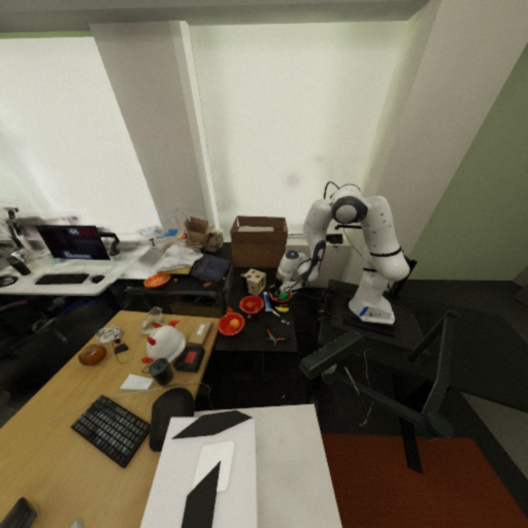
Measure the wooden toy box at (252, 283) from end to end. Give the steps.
True size ~ 18.7 cm
Edge pixels: (250, 292), (257, 270)
Apparent size = sqrt((257 - 250)**2 + (292 - 270)**2) = 23 px
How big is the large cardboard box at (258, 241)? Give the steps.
True size ~ 49.8 cm
Edge pixels: (231, 241), (286, 242)
Apparent size = sqrt((286 - 231)**2 + (242 - 241)**2) = 55 px
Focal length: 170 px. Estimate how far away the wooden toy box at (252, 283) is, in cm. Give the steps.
Depth = focal length * true size / apparent size = 170 * 18.7 / 23 = 138.2 cm
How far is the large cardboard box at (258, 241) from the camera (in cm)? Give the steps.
Depth = focal length * true size / apparent size = 170 * 49.8 / 55 = 153.9 cm
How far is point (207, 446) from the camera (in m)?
0.474
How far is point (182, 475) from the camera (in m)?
0.433
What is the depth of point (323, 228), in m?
0.764
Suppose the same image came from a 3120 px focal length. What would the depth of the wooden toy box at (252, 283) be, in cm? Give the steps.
Depth = focal length * true size / apparent size = 3120 * 18.7 / 23 = 2536.7 cm
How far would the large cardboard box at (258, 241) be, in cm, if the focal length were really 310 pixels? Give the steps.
Depth = focal length * true size / apparent size = 310 * 49.8 / 55 = 280.7 cm
